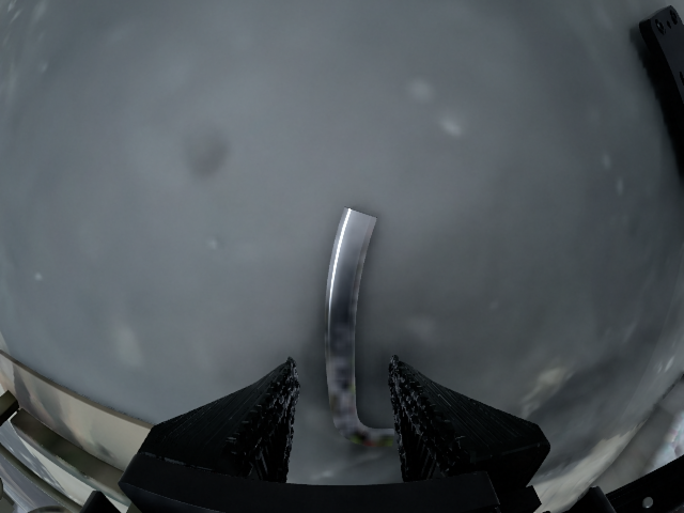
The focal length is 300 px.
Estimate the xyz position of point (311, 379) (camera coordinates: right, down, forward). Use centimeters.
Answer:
(-1.5, 6.0, 13.6)

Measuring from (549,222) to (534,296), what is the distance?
37 millimetres

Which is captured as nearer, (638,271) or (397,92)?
(397,92)

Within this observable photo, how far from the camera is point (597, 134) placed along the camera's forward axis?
0.10m

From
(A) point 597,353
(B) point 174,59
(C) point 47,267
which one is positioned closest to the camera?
(B) point 174,59

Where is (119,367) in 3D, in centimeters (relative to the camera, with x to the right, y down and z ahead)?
(-13.4, 6.7, 13.6)

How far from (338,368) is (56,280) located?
17.5 cm

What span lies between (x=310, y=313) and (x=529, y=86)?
0.467 feet

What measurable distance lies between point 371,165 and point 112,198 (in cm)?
12.0

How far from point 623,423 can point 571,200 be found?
0.27m

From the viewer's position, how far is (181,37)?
92 mm

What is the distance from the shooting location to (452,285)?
0.12m

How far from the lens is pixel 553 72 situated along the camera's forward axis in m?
0.10

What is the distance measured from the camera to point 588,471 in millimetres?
191

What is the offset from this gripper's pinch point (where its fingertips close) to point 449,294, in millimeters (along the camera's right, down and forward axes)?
(46, -33, 3)

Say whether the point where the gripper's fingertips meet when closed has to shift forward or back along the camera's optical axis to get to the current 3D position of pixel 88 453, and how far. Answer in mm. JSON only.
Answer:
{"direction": "forward", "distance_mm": 35}

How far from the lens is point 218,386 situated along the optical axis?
0.14 meters

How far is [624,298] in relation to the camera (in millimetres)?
129

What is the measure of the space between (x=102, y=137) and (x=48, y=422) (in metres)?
0.28

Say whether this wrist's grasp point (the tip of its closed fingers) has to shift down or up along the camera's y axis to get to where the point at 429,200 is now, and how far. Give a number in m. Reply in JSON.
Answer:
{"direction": "up", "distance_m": 0.072}

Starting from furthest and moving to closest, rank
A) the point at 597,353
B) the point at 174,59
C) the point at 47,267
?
1. the point at 597,353
2. the point at 47,267
3. the point at 174,59

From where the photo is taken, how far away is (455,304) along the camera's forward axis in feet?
0.41

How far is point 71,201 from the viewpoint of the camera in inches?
4.32

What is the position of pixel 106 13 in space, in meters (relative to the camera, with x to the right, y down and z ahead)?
(-0.123, -0.127, 0.083)

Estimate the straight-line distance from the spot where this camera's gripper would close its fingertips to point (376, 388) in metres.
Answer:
0.03

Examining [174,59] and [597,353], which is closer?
[174,59]

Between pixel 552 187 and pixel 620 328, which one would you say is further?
pixel 620 328
